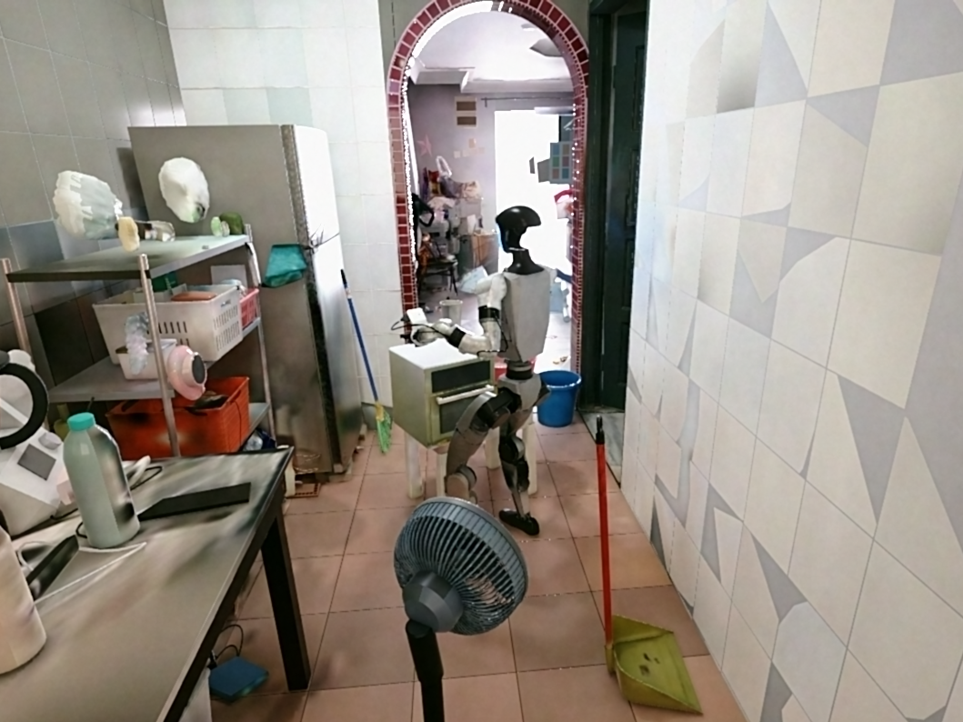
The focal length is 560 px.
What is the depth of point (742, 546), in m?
1.48
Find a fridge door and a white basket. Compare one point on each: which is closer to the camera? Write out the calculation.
Fridge door: pixel (344, 408), depth: about 268.4 cm
White basket: pixel (207, 335), depth: about 176.0 cm
Depths: 176.0 < 268.4
Closer to the camera: white basket
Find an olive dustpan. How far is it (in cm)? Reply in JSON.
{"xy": [668, 686], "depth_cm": 160.1}
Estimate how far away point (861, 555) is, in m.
1.04
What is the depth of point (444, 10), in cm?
263.3
